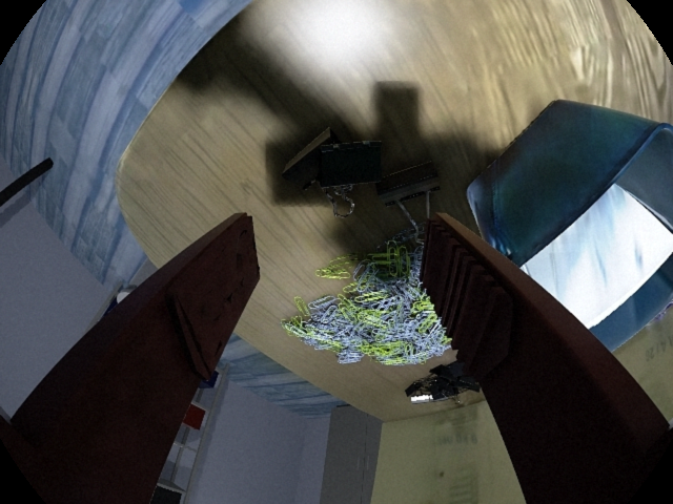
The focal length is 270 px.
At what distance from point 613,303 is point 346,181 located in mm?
200

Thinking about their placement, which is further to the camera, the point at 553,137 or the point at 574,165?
the point at 553,137

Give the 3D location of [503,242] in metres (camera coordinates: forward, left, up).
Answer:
(0.107, -0.078, 0.005)

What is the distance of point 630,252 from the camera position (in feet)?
0.33

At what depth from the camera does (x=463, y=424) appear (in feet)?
1.38

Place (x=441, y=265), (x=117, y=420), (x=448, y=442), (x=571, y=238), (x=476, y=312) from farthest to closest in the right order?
1. (x=448, y=442)
2. (x=571, y=238)
3. (x=441, y=265)
4. (x=476, y=312)
5. (x=117, y=420)

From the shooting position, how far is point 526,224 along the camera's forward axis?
0.321 feet

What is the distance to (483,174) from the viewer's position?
0.503ft

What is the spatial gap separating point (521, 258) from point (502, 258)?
64 mm

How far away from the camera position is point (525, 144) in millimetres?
125

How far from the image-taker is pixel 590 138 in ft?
0.25

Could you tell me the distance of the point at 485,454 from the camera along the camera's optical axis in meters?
0.34

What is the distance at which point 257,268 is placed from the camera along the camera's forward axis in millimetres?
79

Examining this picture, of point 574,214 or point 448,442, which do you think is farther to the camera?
point 448,442

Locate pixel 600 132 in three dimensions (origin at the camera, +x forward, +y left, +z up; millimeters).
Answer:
(71, -125, 56)

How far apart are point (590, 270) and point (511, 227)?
4.22 inches

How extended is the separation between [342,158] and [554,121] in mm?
135

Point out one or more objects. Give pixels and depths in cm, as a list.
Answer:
- binder clip (350,163): 14.9 cm
